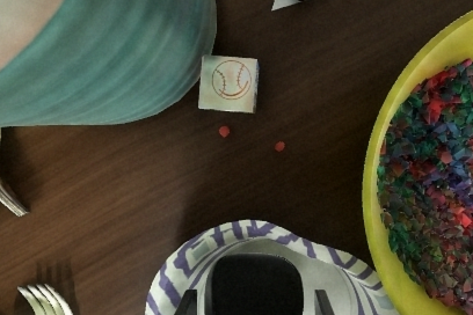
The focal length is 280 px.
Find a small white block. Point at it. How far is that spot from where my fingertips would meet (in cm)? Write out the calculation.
Where the fingertips would meet: at (256, 299), depth: about 16.5 cm
Small white block: at (227, 88), depth: about 15.5 cm
Forward = object depth - fingertip depth = 15.5 - 16.5 = -1.0 cm
Right of the fingertips: about -1.5 cm
Down from the fingertips: about -12.2 cm
Total distance = sqrt(forward^2 + right^2 + down^2) = sqrt((-1.0)^2 + (-1.5)^2 + (-12.2)^2) = 12.3 cm
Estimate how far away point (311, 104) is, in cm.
18.5
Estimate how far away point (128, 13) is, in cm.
8.4
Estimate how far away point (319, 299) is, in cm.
14.7
